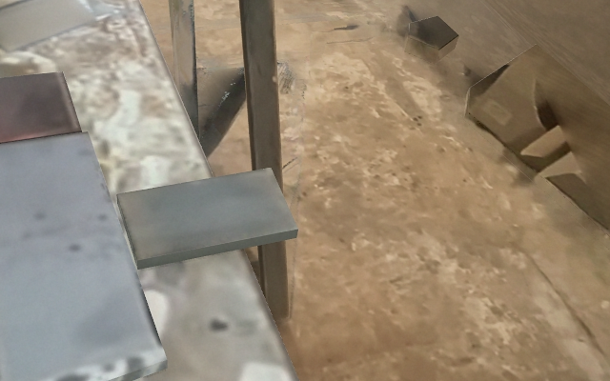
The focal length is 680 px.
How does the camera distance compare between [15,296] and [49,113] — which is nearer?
[15,296]

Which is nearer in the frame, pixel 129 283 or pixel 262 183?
pixel 129 283

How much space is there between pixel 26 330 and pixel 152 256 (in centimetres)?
4.2

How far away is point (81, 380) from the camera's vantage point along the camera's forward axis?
0.591ft

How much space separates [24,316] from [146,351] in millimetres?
36

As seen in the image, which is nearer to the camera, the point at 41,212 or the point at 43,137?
the point at 41,212

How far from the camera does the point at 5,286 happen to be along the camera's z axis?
19.7cm

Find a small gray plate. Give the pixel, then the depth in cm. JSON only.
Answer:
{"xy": [258, 205], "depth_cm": 23.5}

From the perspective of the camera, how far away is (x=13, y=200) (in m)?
0.22

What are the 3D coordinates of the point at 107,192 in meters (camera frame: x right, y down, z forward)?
(-0.067, 0.001, 0.229)

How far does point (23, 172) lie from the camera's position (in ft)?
0.76

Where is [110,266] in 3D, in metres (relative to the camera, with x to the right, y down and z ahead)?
(-0.060, 0.023, 0.208)

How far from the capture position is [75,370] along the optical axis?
182mm

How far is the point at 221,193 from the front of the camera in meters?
0.24

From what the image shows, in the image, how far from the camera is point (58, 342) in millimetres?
187

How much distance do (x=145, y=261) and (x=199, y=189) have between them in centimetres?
3.6

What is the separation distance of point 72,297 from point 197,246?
41 mm

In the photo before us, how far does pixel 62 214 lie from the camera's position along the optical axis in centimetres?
21.9
